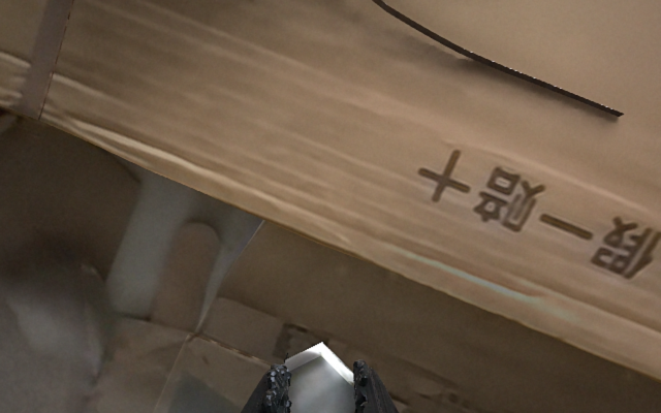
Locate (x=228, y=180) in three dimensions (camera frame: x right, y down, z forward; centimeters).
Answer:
(-4.0, -1.0, 16.8)

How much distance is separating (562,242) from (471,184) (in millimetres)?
40

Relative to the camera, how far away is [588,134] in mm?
152

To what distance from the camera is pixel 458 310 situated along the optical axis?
0.268 meters

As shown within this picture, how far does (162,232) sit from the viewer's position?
10.93 inches

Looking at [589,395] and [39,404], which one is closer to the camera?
[589,395]

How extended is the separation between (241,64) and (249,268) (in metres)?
0.151

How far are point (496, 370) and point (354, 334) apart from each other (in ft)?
0.302

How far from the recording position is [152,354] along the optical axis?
0.291m

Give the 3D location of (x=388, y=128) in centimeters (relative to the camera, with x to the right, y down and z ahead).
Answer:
(2.2, -2.9, 15.8)

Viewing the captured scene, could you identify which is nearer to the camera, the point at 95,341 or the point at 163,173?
the point at 163,173

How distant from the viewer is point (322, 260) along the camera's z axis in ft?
0.894

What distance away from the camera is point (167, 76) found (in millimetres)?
163

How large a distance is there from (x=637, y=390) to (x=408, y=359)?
14.2 centimetres

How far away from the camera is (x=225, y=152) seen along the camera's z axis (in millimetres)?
165

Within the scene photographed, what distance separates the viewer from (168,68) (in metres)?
0.163

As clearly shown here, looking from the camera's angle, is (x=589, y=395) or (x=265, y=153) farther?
(x=589, y=395)
